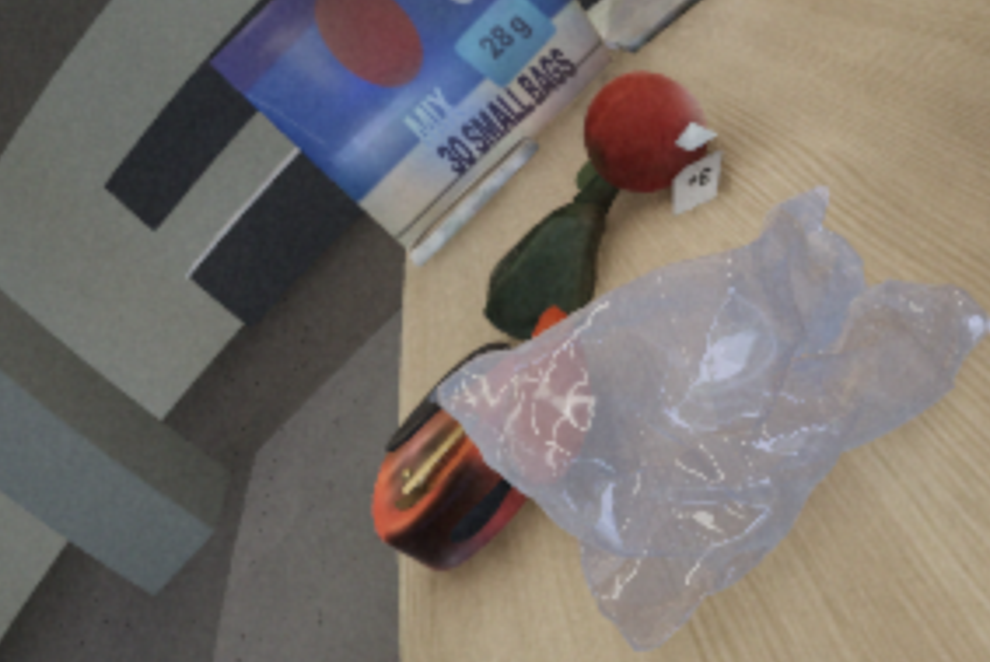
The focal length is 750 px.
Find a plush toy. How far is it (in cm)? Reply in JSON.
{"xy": [662, 145], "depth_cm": 40.6}
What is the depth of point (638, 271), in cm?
40.0
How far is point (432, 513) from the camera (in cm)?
31.1
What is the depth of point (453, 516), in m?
0.314
